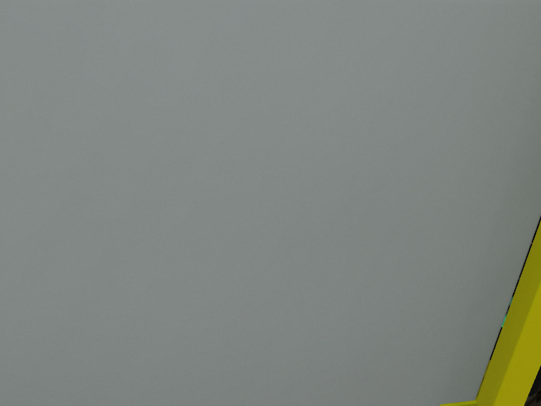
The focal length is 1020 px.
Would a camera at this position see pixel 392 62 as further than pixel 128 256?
No

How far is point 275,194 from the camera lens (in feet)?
2.744

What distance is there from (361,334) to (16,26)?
477 millimetres

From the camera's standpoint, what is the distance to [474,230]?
913 mm

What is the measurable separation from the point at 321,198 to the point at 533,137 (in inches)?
7.13

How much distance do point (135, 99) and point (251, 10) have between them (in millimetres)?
110

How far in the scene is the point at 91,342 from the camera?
934 millimetres

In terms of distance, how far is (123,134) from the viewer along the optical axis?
2.503 feet

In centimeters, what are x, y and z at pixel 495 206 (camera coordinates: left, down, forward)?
(-19.7, 0.3, 89.5)

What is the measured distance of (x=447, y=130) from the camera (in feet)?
2.685

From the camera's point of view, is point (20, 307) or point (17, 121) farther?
point (20, 307)

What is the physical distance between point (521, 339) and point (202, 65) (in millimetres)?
450

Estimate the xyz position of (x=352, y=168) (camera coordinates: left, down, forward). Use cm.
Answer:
(-6.7, -2.8, 83.1)

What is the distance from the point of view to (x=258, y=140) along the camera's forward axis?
0.791 m

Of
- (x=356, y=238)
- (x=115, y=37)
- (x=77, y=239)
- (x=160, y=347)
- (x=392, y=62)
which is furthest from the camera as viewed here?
(x=160, y=347)

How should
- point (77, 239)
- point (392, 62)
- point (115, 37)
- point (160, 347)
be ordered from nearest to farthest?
1. point (115, 37)
2. point (392, 62)
3. point (77, 239)
4. point (160, 347)

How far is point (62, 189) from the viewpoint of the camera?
0.792 meters

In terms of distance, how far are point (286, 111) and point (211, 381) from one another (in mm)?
348

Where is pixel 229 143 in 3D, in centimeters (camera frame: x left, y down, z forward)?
(3.2, -4.6, 78.7)

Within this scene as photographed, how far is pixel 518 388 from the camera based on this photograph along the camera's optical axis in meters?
1.049

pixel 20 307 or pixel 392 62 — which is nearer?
pixel 392 62

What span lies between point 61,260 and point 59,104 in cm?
16.7

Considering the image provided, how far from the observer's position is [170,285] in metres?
0.895
